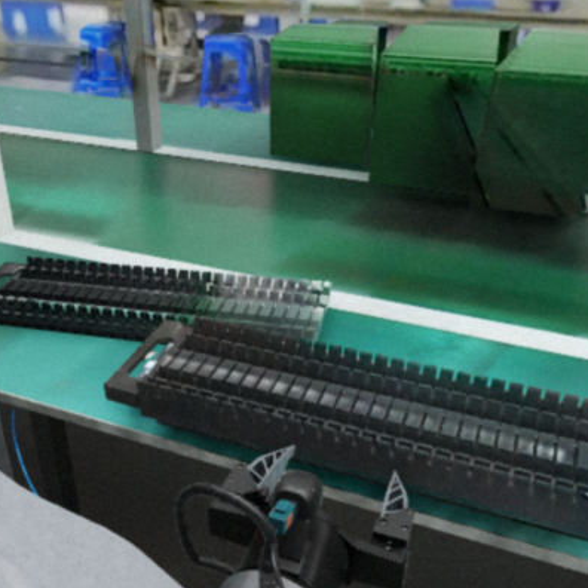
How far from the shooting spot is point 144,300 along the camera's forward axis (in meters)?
0.877

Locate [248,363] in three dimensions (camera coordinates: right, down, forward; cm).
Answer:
(-4.5, 6.9, 72.4)

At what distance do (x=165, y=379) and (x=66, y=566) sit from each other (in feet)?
1.292

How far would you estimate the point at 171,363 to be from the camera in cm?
70.6

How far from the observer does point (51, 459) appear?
1282 millimetres

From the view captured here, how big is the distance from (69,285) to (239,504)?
57.2 centimetres

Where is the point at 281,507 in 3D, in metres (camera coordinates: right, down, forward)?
(-0.008, 0.127, 0.437)

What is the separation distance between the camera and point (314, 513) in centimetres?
46.0

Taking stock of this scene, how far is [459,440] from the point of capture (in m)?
0.612

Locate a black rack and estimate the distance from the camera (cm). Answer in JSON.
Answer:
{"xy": [260, 386], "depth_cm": 66.8}

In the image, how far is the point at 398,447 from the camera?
0.582 meters

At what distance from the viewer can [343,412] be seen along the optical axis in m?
0.642

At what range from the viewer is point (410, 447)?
601 mm
